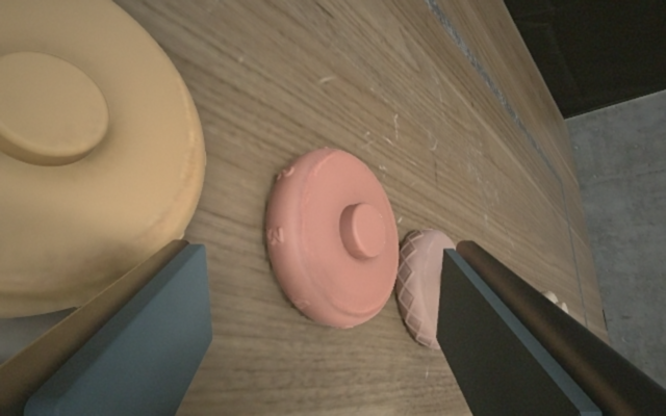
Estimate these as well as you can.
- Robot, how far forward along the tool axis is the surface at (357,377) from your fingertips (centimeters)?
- Around 8.6 cm.
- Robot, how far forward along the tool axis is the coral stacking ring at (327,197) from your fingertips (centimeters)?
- Around 9.0 cm.
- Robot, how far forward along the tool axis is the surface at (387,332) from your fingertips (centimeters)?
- Around 11.4 cm.
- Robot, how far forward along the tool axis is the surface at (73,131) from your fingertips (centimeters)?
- Around 1.8 cm.
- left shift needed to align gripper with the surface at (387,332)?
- Nope.
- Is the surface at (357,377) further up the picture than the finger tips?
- Nope.
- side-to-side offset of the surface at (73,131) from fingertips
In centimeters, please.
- Left 5.7 cm.
